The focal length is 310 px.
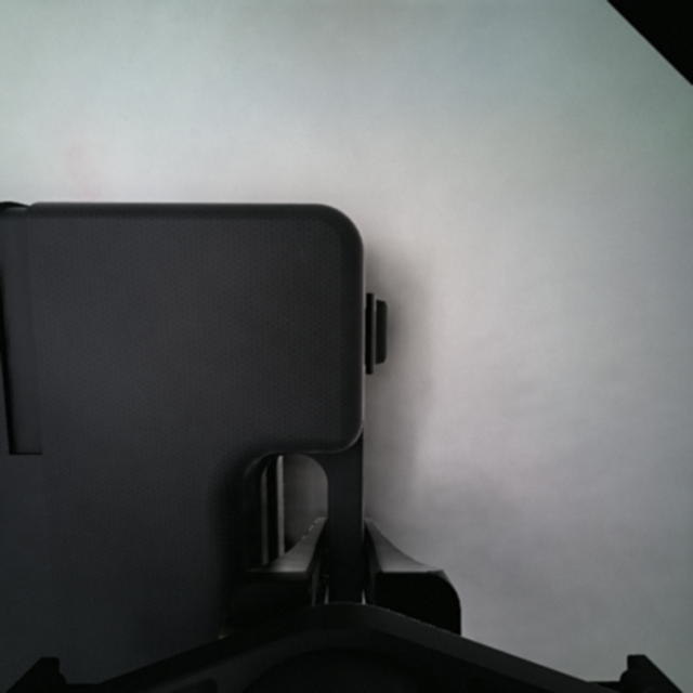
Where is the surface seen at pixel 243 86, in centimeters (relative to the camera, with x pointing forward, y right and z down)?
(14.0, -4.6, -11.6)

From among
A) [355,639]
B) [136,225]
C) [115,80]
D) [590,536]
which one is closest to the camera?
[355,639]

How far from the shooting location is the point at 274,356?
98mm

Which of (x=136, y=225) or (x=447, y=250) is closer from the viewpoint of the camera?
(x=136, y=225)

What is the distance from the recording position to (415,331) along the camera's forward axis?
0.15 m

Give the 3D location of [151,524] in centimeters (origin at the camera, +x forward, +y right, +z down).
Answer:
(10.2, -6.3, 5.8)

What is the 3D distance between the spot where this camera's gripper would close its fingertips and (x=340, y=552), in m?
0.04

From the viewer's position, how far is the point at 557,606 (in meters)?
0.17

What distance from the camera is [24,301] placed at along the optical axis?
0.10 meters

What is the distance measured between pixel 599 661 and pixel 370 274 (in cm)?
24.1

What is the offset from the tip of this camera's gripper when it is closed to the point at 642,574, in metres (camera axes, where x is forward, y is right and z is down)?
(0.009, 0.157, 0.023)

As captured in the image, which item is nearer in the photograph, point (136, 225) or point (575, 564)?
point (136, 225)

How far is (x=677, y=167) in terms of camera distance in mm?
146

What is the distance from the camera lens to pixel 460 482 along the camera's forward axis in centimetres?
15.9

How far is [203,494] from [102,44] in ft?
0.63

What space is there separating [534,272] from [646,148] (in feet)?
0.25

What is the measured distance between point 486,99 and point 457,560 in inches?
8.83

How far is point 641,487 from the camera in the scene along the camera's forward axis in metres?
0.16

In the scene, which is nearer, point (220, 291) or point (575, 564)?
point (220, 291)

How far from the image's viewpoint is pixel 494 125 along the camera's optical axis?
0.14 meters

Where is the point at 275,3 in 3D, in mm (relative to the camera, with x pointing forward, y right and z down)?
(137, -31, -150)

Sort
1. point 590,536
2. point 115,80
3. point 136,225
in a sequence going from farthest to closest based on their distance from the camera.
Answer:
point 590,536, point 115,80, point 136,225

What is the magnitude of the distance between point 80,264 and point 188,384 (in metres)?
0.05

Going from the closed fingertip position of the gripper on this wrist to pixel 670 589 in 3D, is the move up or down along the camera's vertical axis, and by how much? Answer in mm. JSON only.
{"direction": "down", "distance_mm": 32}

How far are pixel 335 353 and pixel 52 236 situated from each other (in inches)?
3.61

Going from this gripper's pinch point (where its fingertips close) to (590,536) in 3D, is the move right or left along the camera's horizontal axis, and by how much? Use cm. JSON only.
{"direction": "right", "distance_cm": 12.8}

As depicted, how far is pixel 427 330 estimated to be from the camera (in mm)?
152
